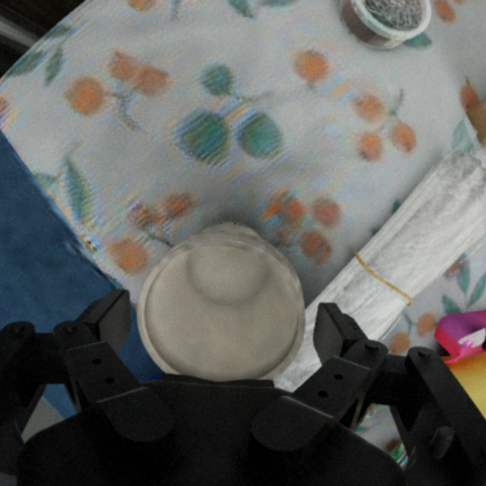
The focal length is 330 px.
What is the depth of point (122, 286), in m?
0.226
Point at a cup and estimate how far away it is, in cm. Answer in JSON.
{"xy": [199, 299], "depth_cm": 21.5}
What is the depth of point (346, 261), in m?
0.233
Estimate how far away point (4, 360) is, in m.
0.073
